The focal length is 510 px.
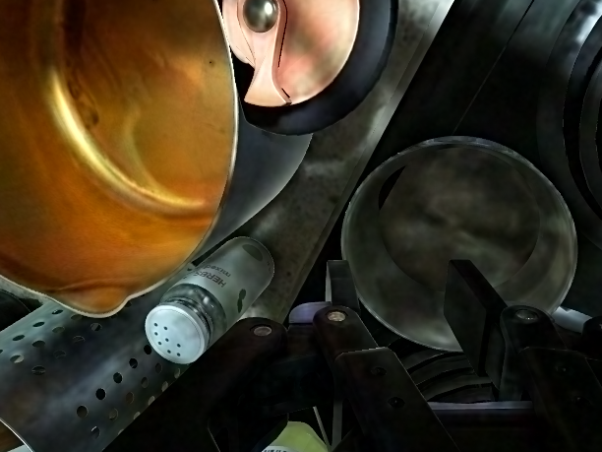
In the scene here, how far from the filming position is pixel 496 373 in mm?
132

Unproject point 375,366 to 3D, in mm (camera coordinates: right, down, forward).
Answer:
(14, 27, 98)

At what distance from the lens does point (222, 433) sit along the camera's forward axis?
0.10 m

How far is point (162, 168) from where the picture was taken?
385 millimetres

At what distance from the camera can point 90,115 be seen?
391 mm

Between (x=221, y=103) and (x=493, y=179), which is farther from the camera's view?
(x=221, y=103)

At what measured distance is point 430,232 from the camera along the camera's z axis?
284 millimetres

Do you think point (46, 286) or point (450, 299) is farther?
point (46, 286)

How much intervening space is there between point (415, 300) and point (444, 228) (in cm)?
4.6

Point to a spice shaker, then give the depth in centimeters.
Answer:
[187, 308], 29.5 centimeters

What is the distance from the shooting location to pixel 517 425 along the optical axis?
0.09m

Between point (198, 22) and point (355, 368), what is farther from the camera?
point (198, 22)

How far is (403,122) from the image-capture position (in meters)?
0.26

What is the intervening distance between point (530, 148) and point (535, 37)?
0.174 ft

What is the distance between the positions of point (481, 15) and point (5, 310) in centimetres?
46.4

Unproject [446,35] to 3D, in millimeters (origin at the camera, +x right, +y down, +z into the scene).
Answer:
(71, -92, 243)

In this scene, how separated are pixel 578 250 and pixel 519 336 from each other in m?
0.17

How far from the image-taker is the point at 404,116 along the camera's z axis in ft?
0.86
